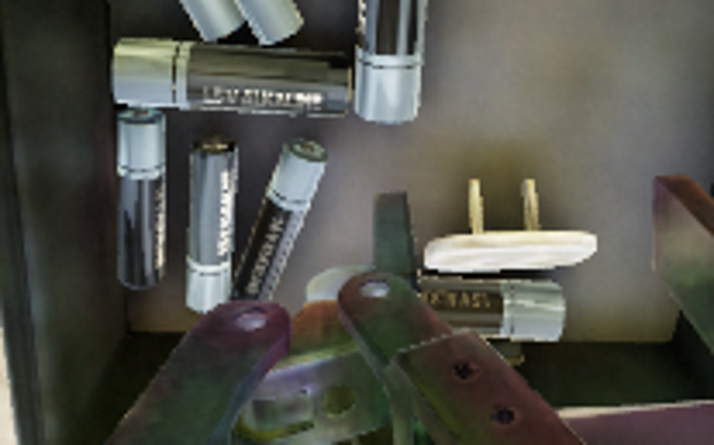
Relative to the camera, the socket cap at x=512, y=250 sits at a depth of 17.7 cm.
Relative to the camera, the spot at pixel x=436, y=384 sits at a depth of 9.6 cm.
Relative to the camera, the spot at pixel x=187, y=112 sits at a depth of 18.7 cm.
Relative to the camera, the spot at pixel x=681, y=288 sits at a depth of 15.7 cm.
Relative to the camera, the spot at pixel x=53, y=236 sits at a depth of 16.5 cm.
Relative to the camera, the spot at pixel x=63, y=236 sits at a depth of 17.0 cm.
